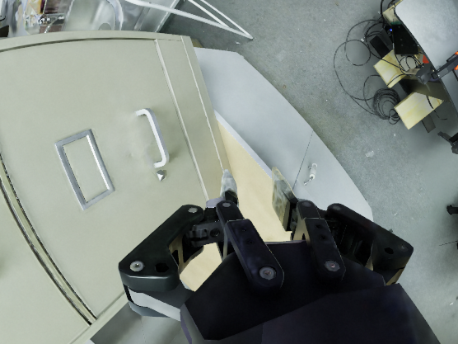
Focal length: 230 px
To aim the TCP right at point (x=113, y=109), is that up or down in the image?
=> Up
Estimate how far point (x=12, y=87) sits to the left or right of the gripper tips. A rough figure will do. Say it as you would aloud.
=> Left twenty-five centimetres
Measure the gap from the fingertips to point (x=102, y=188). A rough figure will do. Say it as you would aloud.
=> Nineteen centimetres
